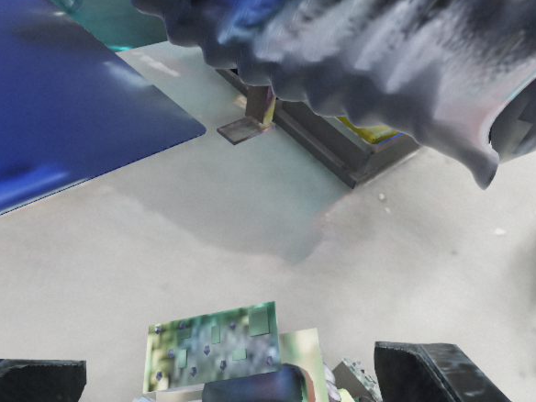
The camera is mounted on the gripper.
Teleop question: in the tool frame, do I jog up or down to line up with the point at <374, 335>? In the gripper's own frame, the vertical direction toward the point at <374, 335> is down.
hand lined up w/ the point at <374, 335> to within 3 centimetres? no
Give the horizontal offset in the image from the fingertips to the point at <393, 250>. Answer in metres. Roughly 0.067 metres to the right for the point at <393, 250>.
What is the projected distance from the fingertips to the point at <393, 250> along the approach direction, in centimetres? The point at <393, 250>: 10.6 centimetres.
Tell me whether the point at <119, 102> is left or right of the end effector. Left!
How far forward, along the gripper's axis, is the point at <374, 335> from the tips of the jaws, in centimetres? Estimated 7.0 centimetres.
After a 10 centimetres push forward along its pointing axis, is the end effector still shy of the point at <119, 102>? yes
